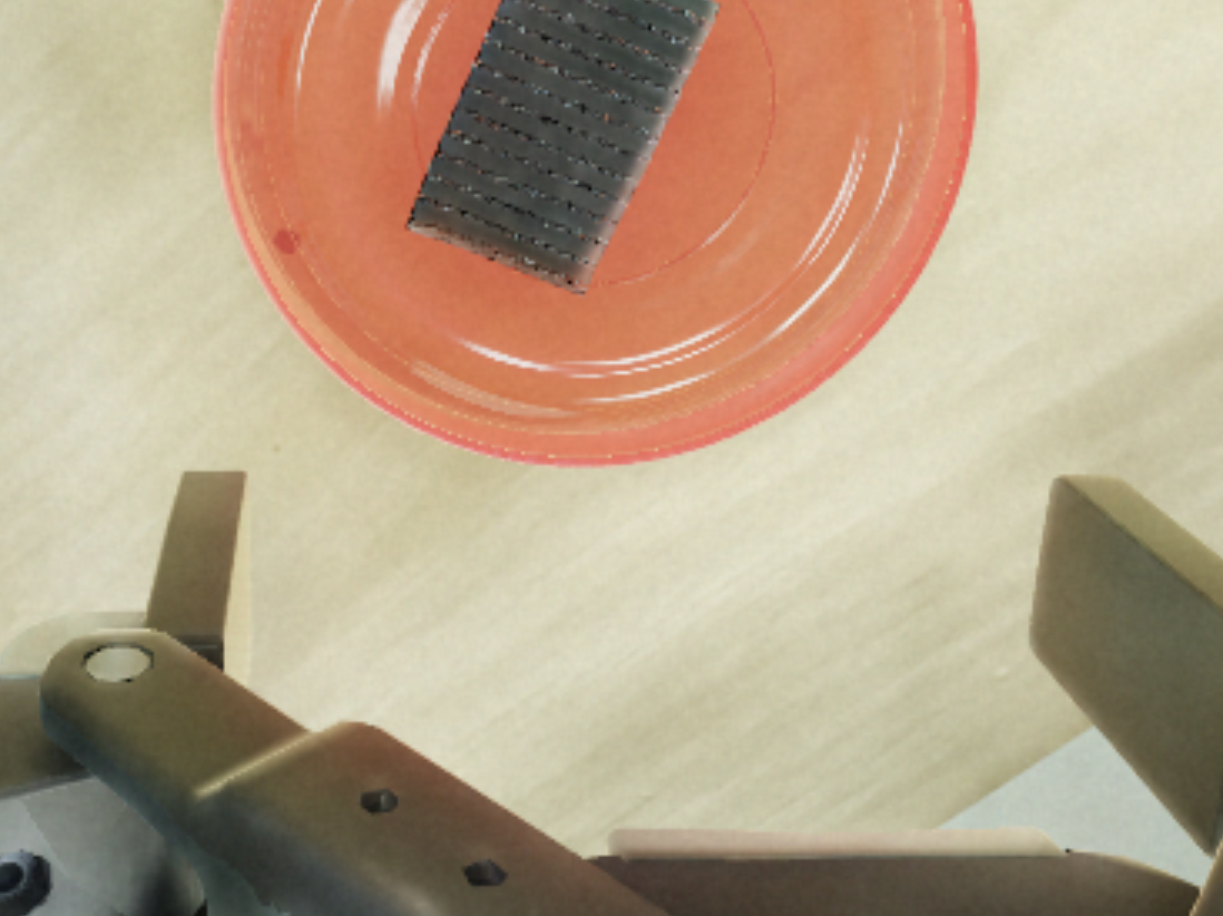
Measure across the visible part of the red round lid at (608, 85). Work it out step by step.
Real size ≈ 9.0 cm
Opposite edges: (213, 85), (979, 85)
Size in the image = 979 − 213 = 766 px
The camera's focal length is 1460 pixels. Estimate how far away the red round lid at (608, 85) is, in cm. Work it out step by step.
Distance = focal length × real size / size in the image = 1460 × 9.0 / 766 = 17.2 cm
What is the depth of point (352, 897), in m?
0.08
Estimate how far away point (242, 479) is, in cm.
15.0
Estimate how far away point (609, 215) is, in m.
0.18
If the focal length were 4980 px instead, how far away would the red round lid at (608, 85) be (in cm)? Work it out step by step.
Distance = focal length × real size / size in the image = 4980 × 9.0 / 766 = 58.5 cm
